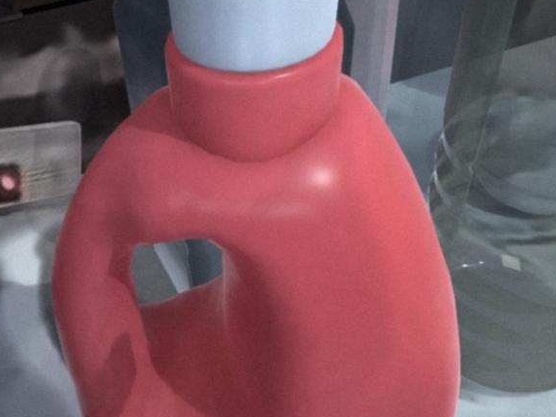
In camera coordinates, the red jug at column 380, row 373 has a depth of 6.7 inches.
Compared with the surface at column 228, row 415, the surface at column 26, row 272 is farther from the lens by 8.2 inches.
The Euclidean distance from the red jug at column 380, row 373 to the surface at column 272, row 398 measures 1.2 inches.
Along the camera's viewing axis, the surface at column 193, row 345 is 8.9 inches out.
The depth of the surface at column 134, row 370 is 7.9 inches.
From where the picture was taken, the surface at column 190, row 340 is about 9.0 inches away.
